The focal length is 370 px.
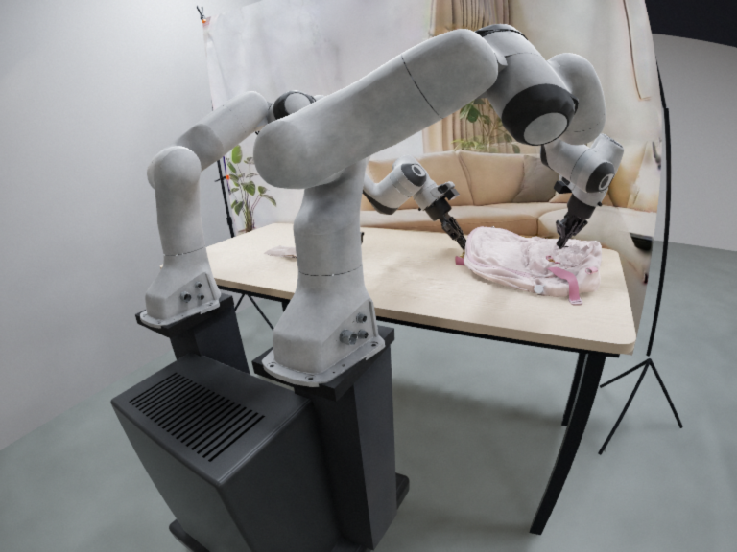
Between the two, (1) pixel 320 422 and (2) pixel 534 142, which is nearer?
(2) pixel 534 142

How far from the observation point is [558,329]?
2.191 feet

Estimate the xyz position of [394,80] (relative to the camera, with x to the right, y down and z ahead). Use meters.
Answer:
(0.034, -0.251, 0.434)

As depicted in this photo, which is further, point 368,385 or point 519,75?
point 368,385

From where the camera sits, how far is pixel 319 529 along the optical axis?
28.84 inches

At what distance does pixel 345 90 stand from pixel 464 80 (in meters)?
0.164

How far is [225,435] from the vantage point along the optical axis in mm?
577

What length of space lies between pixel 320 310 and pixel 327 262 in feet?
0.245

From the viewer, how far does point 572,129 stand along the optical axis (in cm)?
52.9

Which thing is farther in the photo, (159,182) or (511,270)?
(511,270)

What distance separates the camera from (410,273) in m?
1.031

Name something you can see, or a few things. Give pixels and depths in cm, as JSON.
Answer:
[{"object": "pink school bag", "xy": [576, 274], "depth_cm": 81.1}]

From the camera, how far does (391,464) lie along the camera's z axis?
0.808 metres

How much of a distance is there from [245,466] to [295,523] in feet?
0.822

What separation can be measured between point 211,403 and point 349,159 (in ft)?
1.724

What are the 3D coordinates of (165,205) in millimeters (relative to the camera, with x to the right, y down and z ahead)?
(-449, -156, 736)

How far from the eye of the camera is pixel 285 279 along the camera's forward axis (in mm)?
1056

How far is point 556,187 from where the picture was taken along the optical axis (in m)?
0.893
